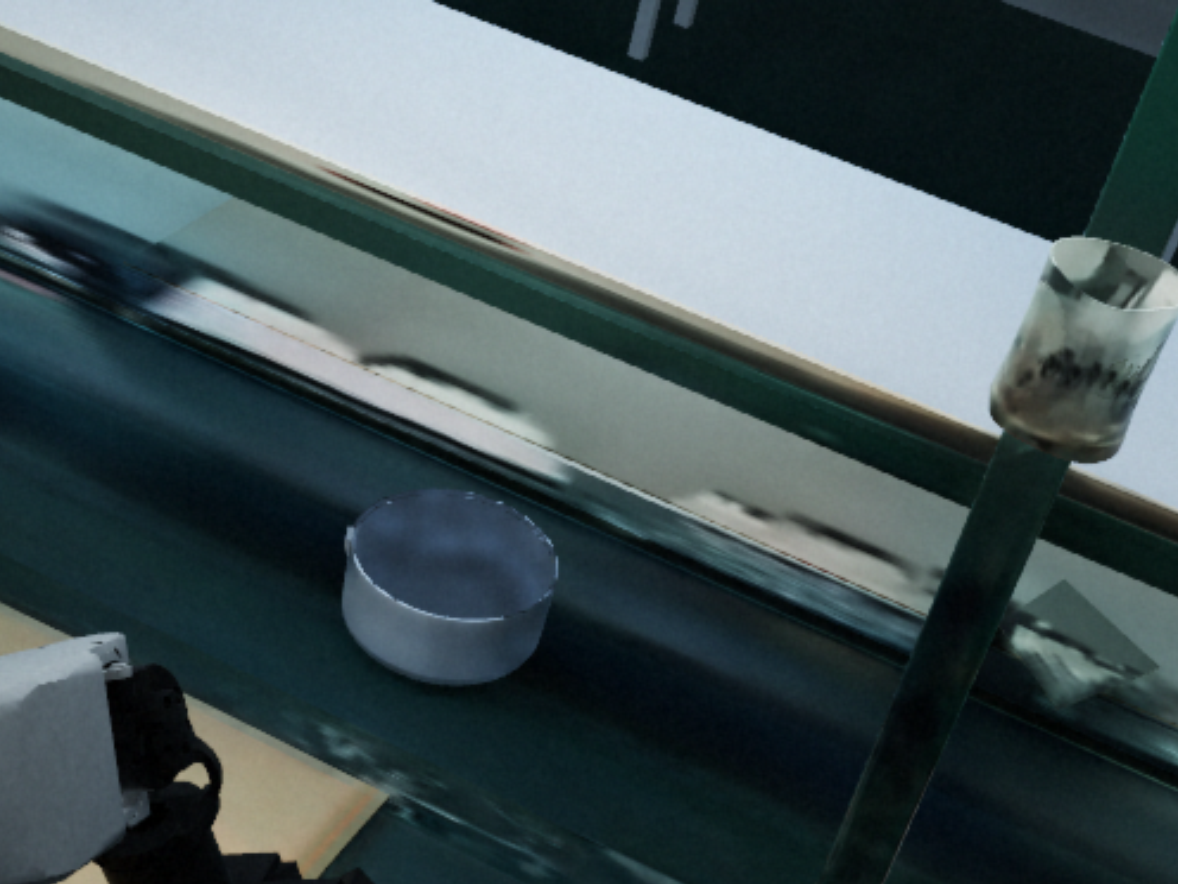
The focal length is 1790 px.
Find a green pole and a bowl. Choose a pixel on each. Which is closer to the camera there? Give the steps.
Green pole: at (1091, 383), depth ≈ 90.1 cm
Bowl: at (450, 595), depth ≈ 152.6 cm
Depths: 90.1 < 152.6
Closer: green pole
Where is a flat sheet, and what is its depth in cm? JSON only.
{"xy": [1036, 630], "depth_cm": 166.7}
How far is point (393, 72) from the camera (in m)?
1.301
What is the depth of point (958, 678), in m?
1.100
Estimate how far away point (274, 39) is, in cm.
130.1
